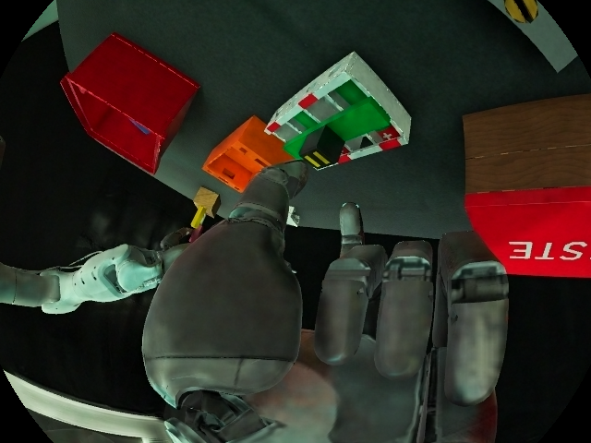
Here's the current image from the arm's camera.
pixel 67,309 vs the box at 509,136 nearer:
box at 509,136
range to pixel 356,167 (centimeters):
23.1
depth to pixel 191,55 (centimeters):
14.6
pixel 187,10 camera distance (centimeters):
10.0
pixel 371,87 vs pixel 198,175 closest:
pixel 371,87
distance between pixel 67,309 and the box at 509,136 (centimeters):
82.6
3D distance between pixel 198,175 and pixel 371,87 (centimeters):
44.9
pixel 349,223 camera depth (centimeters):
14.5
